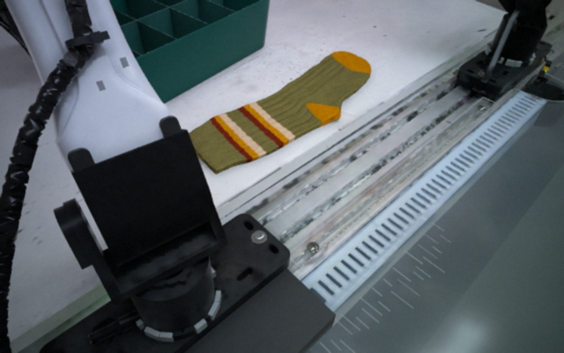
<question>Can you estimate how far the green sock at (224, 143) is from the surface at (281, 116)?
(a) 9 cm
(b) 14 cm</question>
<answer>a</answer>
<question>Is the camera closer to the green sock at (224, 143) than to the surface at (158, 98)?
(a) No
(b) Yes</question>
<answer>a</answer>
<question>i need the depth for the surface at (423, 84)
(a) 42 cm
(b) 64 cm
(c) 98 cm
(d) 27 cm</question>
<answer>b</answer>
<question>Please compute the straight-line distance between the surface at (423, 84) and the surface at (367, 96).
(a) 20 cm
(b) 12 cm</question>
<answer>b</answer>
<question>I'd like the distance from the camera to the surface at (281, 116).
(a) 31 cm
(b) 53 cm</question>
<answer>b</answer>
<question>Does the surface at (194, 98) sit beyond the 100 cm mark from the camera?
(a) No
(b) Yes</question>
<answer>a</answer>
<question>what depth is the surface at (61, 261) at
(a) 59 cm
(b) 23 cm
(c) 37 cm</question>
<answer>c</answer>
